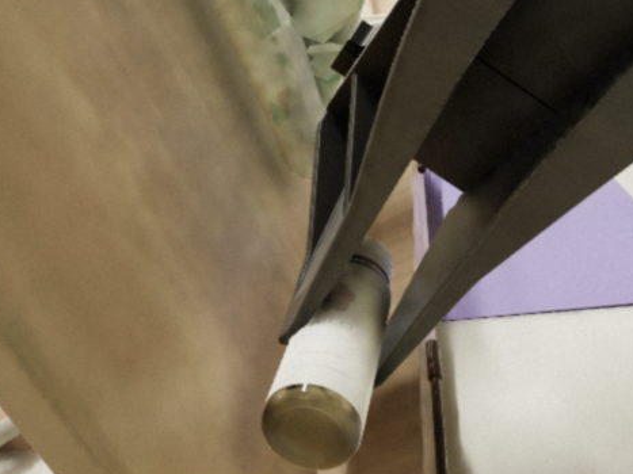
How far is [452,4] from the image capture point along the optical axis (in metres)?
0.174

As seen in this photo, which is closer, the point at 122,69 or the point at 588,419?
the point at 122,69

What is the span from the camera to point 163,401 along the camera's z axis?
6.62 inches

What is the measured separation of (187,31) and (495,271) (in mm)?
192

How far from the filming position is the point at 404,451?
217mm

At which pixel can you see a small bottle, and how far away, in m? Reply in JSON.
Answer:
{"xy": [330, 425], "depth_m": 0.177}

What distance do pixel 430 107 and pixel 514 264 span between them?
0.211m

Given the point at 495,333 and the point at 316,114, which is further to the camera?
the point at 495,333

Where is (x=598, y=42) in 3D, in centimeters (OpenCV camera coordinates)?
(6.9, -4.8, 18.7)

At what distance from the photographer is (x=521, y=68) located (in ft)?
0.667

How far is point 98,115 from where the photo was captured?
0.187 m

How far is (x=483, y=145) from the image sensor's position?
232 mm

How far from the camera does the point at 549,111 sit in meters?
0.211

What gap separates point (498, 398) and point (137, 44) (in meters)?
0.181

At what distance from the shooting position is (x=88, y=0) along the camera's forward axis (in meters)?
0.204

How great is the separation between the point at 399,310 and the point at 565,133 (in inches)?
2.69

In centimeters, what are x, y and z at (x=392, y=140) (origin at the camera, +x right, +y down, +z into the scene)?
(1.9, -2.4, 18.8)

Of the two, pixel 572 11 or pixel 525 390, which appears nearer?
pixel 572 11
